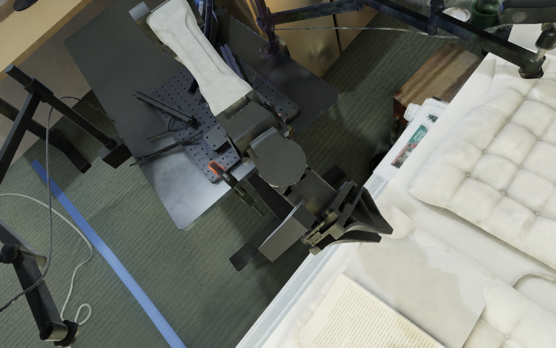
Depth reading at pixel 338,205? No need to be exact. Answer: Around 0.44 m
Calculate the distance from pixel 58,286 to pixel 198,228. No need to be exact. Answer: Around 0.85 m
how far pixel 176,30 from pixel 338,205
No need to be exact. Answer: Around 0.33 m
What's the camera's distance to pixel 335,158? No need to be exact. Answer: Around 1.67 m
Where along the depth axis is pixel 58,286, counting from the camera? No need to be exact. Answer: Around 1.82 m
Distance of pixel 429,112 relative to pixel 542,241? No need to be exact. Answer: Around 0.55 m
